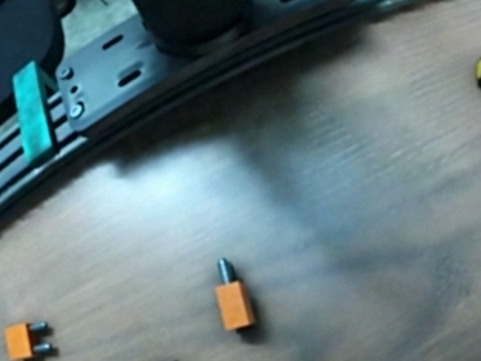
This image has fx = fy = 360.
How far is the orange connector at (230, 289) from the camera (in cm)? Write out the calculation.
Actual span: about 3.6 cm
Edge pixels: (223, 257), (240, 327)
Span in the image = sqrt((240 - 223)^2 + (327 - 257)^2) = 72 px
Depth = focal length * actual span / span in the image = 360 * 3.6 / 72 = 18.0 cm
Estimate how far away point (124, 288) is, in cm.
20.9
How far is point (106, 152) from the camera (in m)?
0.232
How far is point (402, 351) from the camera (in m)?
0.176
